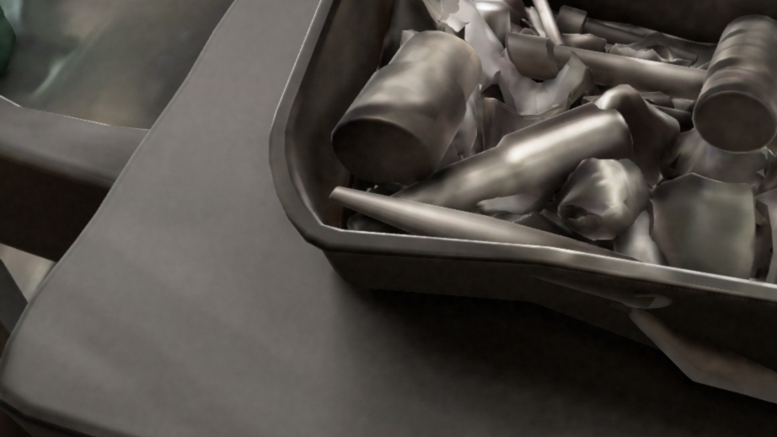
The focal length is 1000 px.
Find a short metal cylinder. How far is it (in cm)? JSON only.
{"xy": [412, 107], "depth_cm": 19.4}
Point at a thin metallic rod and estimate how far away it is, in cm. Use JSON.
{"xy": [546, 24], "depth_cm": 24.0}
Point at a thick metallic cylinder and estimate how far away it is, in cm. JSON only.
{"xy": [725, 100], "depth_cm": 18.3}
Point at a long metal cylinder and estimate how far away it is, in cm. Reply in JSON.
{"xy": [540, 66], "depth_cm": 22.6}
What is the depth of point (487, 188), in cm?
19.7
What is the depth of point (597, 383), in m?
0.214
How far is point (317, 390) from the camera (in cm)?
21.2
